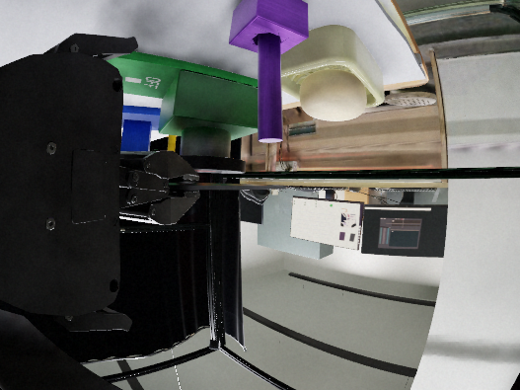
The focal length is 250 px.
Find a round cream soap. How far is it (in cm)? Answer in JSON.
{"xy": [329, 93], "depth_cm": 20.4}
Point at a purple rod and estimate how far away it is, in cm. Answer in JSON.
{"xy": [267, 83], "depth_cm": 14.1}
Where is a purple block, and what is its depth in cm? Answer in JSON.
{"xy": [260, 1], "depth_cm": 12.4}
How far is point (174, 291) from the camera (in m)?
1.559
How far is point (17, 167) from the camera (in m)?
0.031
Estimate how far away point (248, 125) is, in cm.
27.9
